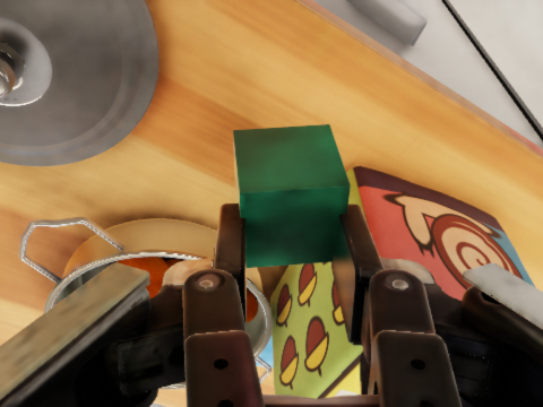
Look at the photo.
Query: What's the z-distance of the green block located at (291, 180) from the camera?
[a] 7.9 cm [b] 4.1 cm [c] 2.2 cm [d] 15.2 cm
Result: [d] 15.2 cm
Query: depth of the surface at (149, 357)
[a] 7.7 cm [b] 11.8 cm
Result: [b] 11.8 cm
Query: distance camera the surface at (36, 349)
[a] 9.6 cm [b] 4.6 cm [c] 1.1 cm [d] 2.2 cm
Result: [a] 9.6 cm
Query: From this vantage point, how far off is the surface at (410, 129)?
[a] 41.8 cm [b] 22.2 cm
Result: [b] 22.2 cm
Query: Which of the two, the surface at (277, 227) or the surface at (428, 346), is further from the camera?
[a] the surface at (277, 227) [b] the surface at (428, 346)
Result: [a] the surface at (277, 227)
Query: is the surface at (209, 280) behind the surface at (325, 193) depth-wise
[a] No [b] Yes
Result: [a] No
